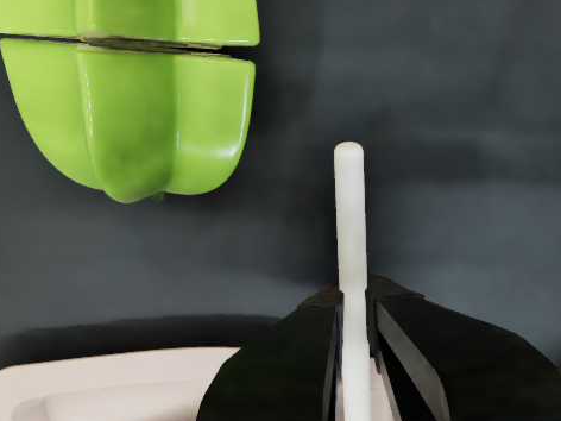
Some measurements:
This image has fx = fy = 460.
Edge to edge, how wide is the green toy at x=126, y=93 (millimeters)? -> 29 millimeters
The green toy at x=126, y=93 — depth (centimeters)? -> 8 centimeters
